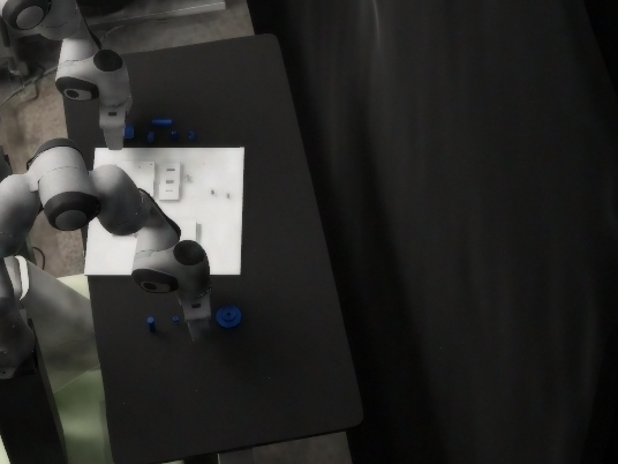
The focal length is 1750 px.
I want the one farther from the camera, the spot at pixel x=295, y=448 or the spot at pixel x=201, y=358.
A: the spot at pixel x=295, y=448 B: the spot at pixel x=201, y=358
A
Estimate how far from the lens the spot at pixel x=113, y=255 is.
A: 10.68 m B: 2.77 m C: 4.35 m D: 6.81 m
C
Camera-to-spot at pixel x=127, y=10 range?
A: 12.89 m B: 5.97 m
B
Estimate how far from the lens the spot at pixel x=21, y=167 is.
A: 3.42 m B: 5.66 m
B
Could you estimate how far the spot at pixel x=114, y=59 is from the camera?
A: 4.29 m B: 8.84 m C: 2.09 m
A
From the camera, how far is the spot at pixel x=205, y=349?
A: 2.63 m B: 4.21 m
B
Kindly provide the distance between the spot at pixel x=21, y=167 and the spot at pixel x=127, y=10.
A: 0.70 m B: 0.39 m
A
